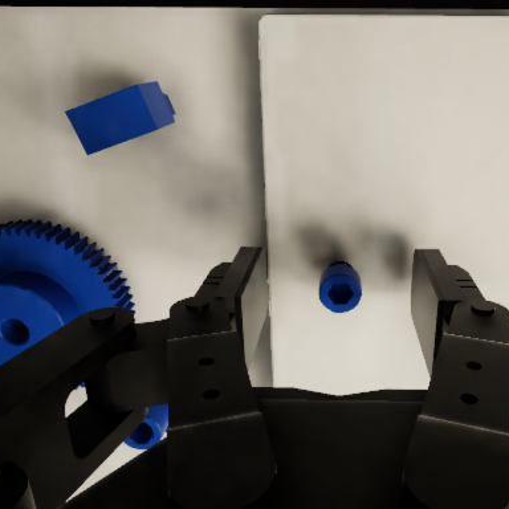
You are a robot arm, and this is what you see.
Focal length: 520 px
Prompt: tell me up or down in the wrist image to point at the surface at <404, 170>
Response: up

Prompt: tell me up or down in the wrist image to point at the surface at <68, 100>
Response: up

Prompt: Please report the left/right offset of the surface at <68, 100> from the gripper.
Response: 84 millimetres left

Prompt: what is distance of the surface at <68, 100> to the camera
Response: 160 millimetres

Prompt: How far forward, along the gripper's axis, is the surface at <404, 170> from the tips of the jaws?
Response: 12 millimetres

